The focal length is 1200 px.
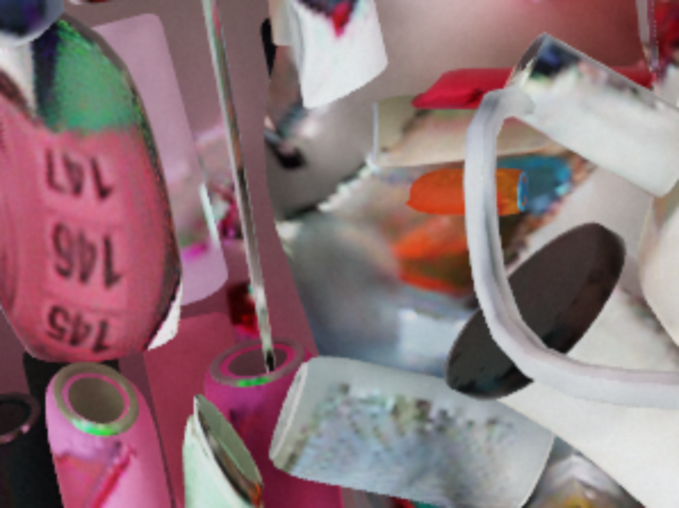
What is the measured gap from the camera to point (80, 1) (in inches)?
6.94

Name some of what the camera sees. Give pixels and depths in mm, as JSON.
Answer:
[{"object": "pink tape measure", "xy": [115, 228], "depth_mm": 149}, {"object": "white cable", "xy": [520, 338], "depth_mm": 117}, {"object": "translucent container", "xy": [386, 447], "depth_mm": 164}]

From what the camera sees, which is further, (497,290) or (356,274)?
(356,274)

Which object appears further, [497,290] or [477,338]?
[477,338]

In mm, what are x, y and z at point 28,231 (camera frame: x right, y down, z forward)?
(-40, -3, 151)

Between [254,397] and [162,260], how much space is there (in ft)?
0.08

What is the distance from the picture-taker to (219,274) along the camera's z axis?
0.639ft

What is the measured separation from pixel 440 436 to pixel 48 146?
0.213 ft

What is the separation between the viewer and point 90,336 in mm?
155

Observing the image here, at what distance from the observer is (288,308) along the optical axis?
20.2 cm

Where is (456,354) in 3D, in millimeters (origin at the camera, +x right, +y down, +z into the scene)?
(15, 13, 160)

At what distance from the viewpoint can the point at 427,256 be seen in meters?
0.17

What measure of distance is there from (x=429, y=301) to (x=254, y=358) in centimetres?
2.7

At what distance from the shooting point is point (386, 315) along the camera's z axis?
174mm

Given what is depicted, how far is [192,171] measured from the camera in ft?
0.62

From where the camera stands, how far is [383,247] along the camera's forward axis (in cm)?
16.9
